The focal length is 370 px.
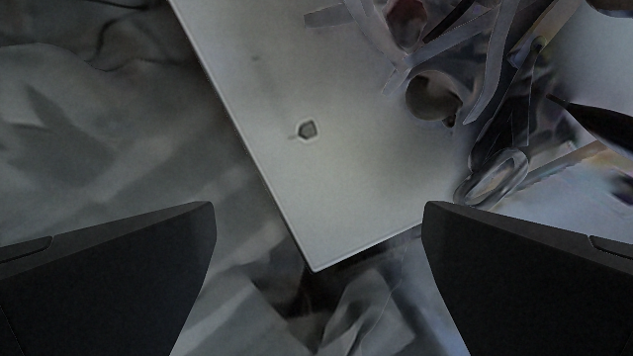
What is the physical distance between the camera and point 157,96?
279 mm

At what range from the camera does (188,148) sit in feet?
1.02

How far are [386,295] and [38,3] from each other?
14.20 inches

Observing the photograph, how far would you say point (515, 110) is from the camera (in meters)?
0.23

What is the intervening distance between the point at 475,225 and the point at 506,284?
0.01 metres

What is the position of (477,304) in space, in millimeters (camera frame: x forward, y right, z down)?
(62, 27, 21)

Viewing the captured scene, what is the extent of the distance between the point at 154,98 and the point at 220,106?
0.05 m

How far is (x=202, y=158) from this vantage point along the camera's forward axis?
1.048 ft

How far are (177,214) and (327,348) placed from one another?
0.900 ft

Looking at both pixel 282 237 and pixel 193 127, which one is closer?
pixel 193 127

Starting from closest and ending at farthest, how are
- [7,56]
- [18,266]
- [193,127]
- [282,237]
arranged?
[18,266]
[7,56]
[193,127]
[282,237]

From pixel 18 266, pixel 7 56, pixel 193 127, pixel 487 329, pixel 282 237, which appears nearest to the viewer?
pixel 18 266

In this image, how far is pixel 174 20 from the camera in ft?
0.94

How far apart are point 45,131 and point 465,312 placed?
0.871 ft

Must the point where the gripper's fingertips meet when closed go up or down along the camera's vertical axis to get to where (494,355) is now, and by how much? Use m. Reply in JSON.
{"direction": "down", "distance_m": 0.019}

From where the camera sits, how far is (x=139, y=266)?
55 millimetres

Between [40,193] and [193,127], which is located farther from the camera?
[193,127]

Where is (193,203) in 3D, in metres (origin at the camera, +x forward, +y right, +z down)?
(0.081, -0.027, 0.006)

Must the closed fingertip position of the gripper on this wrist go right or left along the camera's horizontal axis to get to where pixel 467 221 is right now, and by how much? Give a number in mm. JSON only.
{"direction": "right", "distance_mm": 26}

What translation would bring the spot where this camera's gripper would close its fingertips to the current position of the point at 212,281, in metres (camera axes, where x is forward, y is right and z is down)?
(0.237, -0.093, 0.083)

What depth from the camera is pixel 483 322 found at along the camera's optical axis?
61 mm

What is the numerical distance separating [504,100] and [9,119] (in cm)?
30.3

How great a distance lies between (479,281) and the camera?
6.1 cm

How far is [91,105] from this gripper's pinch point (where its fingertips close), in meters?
0.20

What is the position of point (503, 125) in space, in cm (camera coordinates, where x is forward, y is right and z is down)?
(24.0, 12.3, -3.5)

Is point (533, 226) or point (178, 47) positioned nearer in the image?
point (533, 226)

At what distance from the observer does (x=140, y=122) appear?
27.3 centimetres
